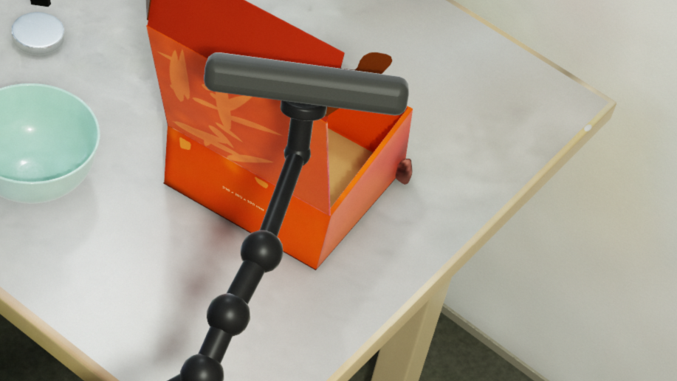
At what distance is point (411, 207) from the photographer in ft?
6.057

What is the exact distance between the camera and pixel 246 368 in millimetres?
1665

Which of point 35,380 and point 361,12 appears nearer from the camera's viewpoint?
point 361,12

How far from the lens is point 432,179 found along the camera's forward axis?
1881 millimetres

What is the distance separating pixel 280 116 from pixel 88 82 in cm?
43.0

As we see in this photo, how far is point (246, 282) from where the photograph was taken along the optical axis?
128.1 centimetres

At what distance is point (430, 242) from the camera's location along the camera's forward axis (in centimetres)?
181.6

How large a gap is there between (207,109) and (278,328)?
0.826 feet

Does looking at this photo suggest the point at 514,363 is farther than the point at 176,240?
Yes

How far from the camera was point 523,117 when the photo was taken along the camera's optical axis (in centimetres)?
197.0

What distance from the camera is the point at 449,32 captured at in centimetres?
205.3

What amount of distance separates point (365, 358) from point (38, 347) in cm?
98.1

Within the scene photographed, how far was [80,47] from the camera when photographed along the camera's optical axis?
1.941 metres

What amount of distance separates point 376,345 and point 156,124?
388 mm

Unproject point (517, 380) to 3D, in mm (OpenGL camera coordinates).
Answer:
(300, -317, -2640)

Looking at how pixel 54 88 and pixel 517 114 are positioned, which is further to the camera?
pixel 517 114

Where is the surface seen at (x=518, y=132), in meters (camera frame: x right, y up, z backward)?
(0.222, 0.071, -1.952)
